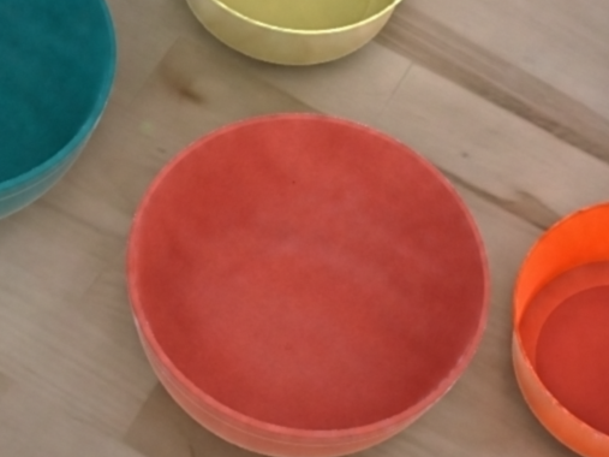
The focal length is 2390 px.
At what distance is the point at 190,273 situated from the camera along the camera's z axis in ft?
3.32

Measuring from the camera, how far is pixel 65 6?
3.386 ft

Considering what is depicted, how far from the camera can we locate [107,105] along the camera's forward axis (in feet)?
3.50

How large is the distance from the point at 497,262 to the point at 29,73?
223 millimetres

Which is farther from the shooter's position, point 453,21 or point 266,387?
point 453,21

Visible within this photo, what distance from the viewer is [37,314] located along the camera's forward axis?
1010mm

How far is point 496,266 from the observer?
3.452 ft

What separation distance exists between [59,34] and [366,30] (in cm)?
13.8

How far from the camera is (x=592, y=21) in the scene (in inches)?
44.28

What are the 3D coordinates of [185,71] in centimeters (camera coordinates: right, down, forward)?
(-5.4, -7.1, 108.0)

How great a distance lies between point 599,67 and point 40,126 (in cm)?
26.5

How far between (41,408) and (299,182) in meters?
0.14

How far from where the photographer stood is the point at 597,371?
1029mm

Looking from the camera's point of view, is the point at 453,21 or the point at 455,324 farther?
the point at 453,21

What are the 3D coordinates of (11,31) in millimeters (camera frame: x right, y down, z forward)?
(-130, -87, 1054)

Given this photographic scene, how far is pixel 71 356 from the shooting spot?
1.00 m
